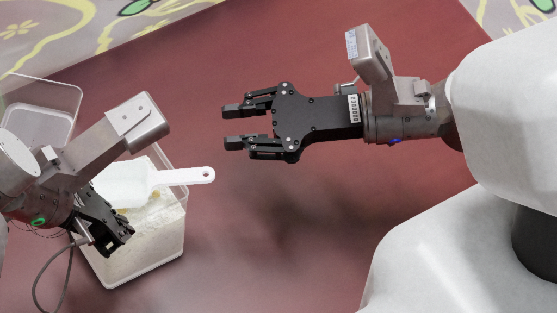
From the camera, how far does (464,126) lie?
102.8cm

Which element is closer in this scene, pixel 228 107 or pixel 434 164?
pixel 228 107

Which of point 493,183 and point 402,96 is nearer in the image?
point 493,183

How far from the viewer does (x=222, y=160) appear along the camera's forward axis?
1.74 metres

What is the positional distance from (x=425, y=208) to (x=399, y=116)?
24.1 cm

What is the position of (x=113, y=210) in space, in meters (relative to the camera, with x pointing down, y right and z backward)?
(0.056, -0.173, -1.497)

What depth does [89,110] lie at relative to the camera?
5.798ft

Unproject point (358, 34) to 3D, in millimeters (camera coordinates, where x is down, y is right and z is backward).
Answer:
(-122, 80, -1433)

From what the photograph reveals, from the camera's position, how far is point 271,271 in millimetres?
1664

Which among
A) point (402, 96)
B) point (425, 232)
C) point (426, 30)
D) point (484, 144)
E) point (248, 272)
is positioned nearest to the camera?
point (484, 144)

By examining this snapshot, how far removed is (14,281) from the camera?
5.344ft

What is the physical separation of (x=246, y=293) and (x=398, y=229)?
533 millimetres

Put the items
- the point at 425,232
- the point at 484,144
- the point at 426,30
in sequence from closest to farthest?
the point at 484,144 → the point at 425,232 → the point at 426,30

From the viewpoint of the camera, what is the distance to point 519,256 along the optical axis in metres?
1.11

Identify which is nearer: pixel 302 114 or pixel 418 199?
pixel 302 114

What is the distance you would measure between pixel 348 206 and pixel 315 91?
0.569 ft

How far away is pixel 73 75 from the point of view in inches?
70.66

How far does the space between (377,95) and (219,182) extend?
0.31 m

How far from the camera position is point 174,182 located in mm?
1562

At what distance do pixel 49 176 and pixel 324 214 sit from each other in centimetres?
45.8

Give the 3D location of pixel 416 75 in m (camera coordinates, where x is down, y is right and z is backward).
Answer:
(-0.104, 0.177, -1.840)

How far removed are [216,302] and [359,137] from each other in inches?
10.31

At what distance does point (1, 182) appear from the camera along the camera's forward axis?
127.6 centimetres
